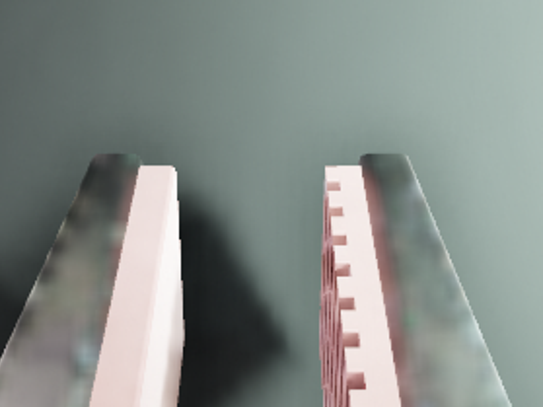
Measured in 3D, the distance from point <487, 224> to point <466, 14> is 2.2 centimeters.
In the comparison between point <139, 392> and point <487, 224>, the closer to the camera is point <139, 392>.
Measured from the camera, point <534, 349> is 11.0 centimeters away.
Point <172, 104> sits 10.9 centimeters from the camera.
Point <466, 14> has a depth from the camera of 10.6 centimeters.
The vector from point <172, 104> to point <534, 349> has a length of 4.6 centimeters.
